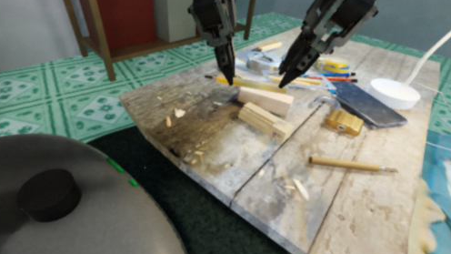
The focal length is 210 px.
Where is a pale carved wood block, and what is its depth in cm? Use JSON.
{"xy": [271, 128], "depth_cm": 37.4}
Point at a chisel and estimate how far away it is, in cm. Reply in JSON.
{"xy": [269, 86], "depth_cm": 31.1}
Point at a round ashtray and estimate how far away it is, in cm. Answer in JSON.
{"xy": [271, 60], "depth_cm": 58.8}
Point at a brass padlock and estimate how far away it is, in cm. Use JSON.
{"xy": [350, 122], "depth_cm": 40.1}
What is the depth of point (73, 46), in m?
1.26
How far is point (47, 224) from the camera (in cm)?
25.1
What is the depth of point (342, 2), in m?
0.20
